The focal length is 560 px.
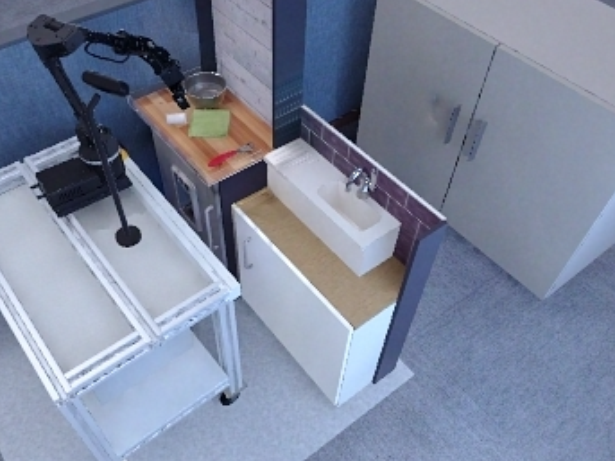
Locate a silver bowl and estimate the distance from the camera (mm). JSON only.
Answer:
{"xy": [205, 83], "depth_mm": 1608}

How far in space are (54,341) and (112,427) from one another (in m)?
0.336

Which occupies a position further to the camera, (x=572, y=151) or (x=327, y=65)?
(x=327, y=65)

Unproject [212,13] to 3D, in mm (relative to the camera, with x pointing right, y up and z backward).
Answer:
(-251, 569, -1492)

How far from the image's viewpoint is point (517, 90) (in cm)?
154.5

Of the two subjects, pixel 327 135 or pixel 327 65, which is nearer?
pixel 327 135

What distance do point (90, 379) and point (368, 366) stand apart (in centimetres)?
76.9

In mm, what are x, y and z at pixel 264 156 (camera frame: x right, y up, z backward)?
(-112, 187, -1444)

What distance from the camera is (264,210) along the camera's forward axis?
4.874 feet

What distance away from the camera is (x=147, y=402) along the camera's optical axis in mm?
1381

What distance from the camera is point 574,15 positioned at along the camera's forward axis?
1643 millimetres

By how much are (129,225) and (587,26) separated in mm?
1338

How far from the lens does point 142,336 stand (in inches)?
43.06

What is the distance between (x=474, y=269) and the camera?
6.394 ft

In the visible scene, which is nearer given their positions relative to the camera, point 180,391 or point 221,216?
point 180,391

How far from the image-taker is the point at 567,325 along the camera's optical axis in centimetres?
182.0

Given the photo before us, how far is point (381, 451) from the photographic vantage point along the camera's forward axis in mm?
1525

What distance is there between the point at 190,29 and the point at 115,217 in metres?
0.631

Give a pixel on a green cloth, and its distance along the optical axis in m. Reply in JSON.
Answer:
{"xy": [212, 122], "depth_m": 1.514}
